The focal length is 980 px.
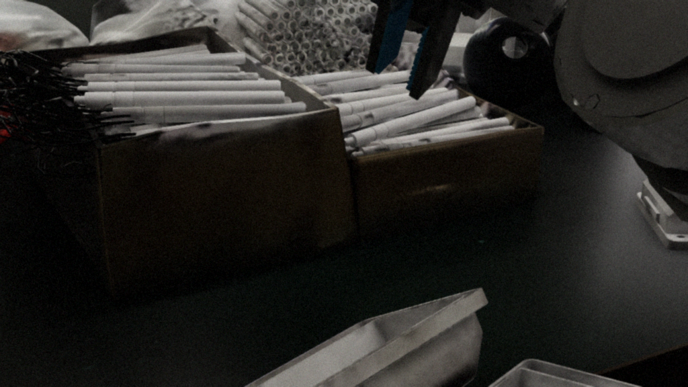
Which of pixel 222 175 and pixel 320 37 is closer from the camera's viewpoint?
pixel 222 175

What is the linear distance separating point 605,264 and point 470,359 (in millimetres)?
258

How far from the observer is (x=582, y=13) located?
0.720 ft

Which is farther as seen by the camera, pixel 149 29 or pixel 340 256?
pixel 149 29

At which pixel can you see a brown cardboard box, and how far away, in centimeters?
(506, 172), 80.8 centimeters

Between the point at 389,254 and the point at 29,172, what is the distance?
0.354m

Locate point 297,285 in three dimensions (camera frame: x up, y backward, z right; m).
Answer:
(-0.065, -0.684, -0.033)

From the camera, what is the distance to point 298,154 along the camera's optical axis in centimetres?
69.7

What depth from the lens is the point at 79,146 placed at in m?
0.673

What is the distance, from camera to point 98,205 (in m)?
0.648

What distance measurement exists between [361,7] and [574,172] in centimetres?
25.5

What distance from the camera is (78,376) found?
577 mm

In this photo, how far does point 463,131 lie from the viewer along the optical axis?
2.628 ft

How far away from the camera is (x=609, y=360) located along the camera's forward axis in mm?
597

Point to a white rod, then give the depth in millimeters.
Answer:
[393, 125], 781 millimeters

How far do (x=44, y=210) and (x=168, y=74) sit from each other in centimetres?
15.9

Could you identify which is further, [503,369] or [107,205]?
[107,205]

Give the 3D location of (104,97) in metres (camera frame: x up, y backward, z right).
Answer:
(0.070, -0.705, -0.173)

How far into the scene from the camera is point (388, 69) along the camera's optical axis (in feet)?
3.106
